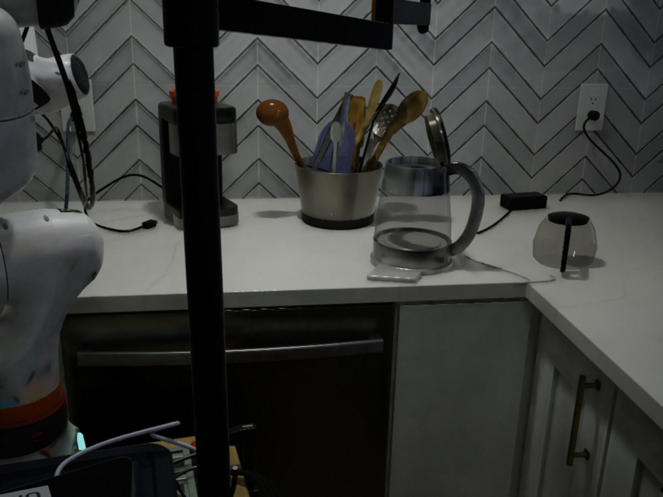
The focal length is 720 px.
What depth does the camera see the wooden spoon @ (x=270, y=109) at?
1.55 m or so.

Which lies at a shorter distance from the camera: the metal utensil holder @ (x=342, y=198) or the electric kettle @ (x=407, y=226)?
That would be the electric kettle.

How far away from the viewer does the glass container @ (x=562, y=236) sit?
Maybe 1.39 m.

